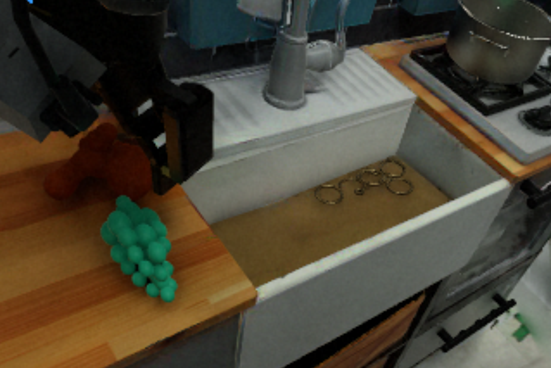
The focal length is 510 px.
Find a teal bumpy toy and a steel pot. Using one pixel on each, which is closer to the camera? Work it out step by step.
Teal bumpy toy: pixel (139, 237), depth ≈ 34.9 cm
Steel pot: pixel (506, 19), depth ≈ 66.0 cm
Comparison: 34.9 < 66.0
Closer: teal bumpy toy
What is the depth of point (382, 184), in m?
0.639
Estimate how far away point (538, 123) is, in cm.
59.6
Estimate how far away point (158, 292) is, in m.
0.356
